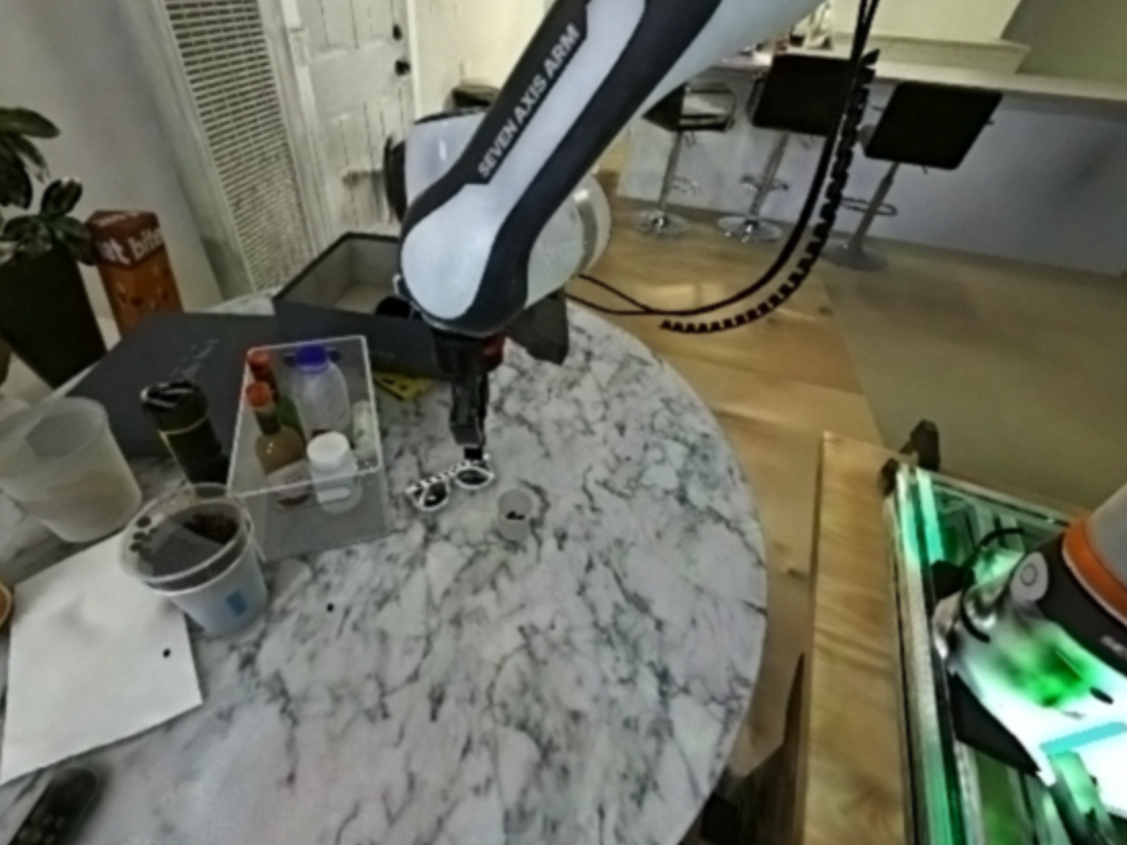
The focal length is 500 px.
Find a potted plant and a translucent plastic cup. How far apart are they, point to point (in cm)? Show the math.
Potted plant: pixel (43, 334), depth ≈ 85.9 cm
Translucent plastic cup: pixel (93, 492), depth ≈ 55.0 cm
Offset across the image ≈ 39.7 cm
Depth offset = 85.9 − 55.0 = 30.9 cm
Total distance = √(offset across the image² + depth offset²) = √(39.7² + 30.9²) = 50.3 cm
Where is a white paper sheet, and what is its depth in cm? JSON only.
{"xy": [56, 661], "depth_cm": 48.4}
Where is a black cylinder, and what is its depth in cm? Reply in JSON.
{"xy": [185, 402], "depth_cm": 48.8}
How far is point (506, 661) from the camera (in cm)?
51.1
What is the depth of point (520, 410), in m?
0.80
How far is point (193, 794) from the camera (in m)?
0.42
